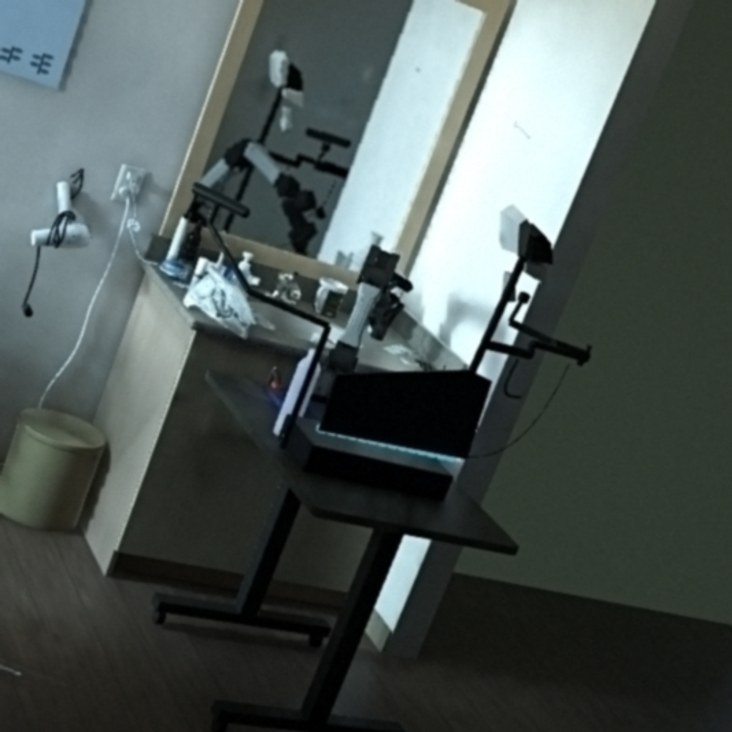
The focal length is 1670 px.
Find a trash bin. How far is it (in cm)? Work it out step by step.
Pixel: (59, 444)
Endpoints: (30, 526), (67, 414)
Apparent size = √((67 − 30)² + (526 − 414)²) = 118 px
Real size ≈ 38.5 cm
Distance from the camera = focal length × real size / apparent size = 1670 × 38.5 / 118 = 544.9 cm
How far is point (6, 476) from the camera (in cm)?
512.1
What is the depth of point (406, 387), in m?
4.238
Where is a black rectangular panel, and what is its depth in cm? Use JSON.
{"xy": [369, 422], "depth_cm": 423.7}
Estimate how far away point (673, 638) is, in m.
6.448
